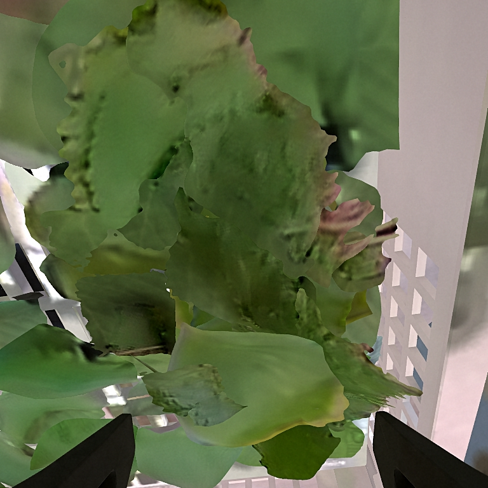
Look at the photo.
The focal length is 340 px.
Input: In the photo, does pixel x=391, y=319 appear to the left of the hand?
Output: Nope.
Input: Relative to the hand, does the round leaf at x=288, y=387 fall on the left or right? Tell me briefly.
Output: That's right.
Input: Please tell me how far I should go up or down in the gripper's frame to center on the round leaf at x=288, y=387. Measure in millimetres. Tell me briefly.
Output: About 4 millimeters up.
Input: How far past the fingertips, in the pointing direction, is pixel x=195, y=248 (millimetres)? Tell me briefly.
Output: That'd be 16 millimeters.
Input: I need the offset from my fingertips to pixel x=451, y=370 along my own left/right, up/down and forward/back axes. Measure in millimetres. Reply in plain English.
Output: 71 millimeters right, 7 millimeters up and 20 millimeters forward from the fingertips.
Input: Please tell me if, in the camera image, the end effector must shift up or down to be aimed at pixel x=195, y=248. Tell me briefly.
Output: Head up to aim at pixel x=195, y=248.
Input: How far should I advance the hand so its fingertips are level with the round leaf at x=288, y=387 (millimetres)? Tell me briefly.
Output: That'd be 14 millimeters.
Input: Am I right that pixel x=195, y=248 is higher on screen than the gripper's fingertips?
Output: Yep.
